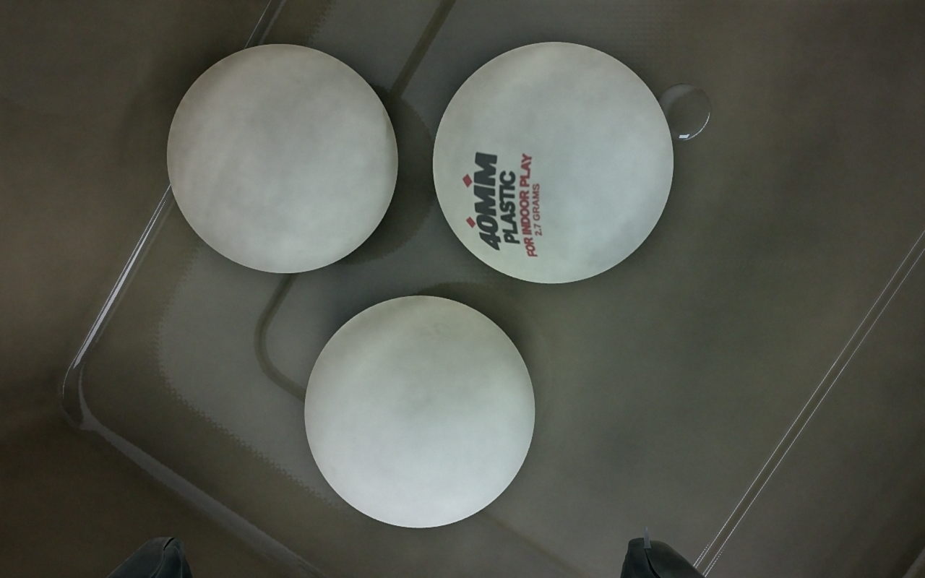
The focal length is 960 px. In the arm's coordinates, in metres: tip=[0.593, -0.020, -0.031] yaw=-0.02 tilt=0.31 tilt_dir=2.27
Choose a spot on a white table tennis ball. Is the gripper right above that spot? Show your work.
White table tennis ball: pixel (431, 365)
Going straight down, the gripper lands at: (464, 507)
Gap right in the picture ≈ -0.004 m
Gap up in the picture ≈ 0.024 m
Picture right, in the arm's axes = (cos(yaw), sin(yaw)) = (cos(-0.02), sin(-0.02)) = (1.000, -0.020)
Picture up, in the arm's axes = (-sin(yaw), cos(yaw)) = (0.020, 1.000)
Move = gap right * picture right + gap up * picture up = -0.004 * (1.000, -0.020) + 0.024 * (0.020, 1.000) = (-0.004, 0.024) m
Target = tip + move = (0.593, -0.020) + (-0.004, 0.024) = (0.589, 0.004) m
Length of the move = sqrt((-0.004)^2 + 0.024^2) = 0.024 m
Lined up (within 0.02 m)? 0.024 >= 0.02, so no
